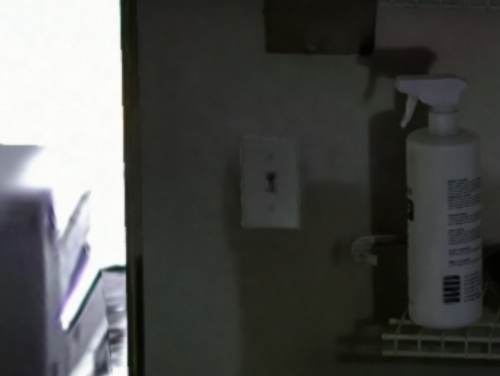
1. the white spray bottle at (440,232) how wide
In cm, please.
8 centimetres
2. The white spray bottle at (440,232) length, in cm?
24 centimetres
